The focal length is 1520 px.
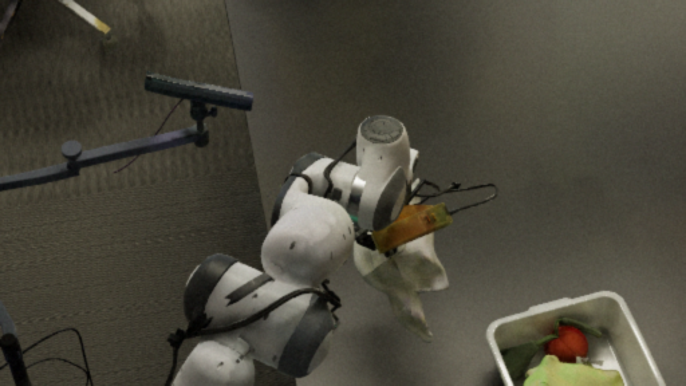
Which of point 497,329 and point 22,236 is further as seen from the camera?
point 22,236

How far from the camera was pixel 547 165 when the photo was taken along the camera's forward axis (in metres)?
3.131

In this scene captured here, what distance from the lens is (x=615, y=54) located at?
10.862 feet

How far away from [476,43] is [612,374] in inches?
36.40

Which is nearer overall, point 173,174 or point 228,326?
point 228,326

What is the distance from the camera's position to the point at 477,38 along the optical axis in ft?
10.983

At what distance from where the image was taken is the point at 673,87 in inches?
127.95

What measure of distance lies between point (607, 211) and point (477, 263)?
0.965ft

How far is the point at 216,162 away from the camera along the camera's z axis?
13.374 ft

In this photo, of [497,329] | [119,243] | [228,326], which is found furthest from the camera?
[119,243]

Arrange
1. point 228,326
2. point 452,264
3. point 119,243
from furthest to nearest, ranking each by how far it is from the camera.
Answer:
1. point 119,243
2. point 452,264
3. point 228,326

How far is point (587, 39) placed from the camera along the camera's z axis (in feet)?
10.953

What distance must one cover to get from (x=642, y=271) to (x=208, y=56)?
1.733m

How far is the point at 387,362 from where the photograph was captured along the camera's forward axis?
2858 mm

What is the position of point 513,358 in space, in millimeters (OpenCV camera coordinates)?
(314, 304, 2801)

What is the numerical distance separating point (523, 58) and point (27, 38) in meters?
1.675

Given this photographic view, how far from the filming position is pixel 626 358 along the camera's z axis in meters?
2.817

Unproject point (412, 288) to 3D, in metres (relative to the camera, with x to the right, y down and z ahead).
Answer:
(0.123, 0.171, 2.724)

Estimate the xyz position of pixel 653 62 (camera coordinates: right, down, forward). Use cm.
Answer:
(67.1, -28.3, 329.5)

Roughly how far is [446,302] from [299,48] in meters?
0.726

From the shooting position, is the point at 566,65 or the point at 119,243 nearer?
the point at 566,65

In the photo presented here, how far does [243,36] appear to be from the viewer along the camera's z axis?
3365mm

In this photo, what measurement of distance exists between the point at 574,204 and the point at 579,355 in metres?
0.394
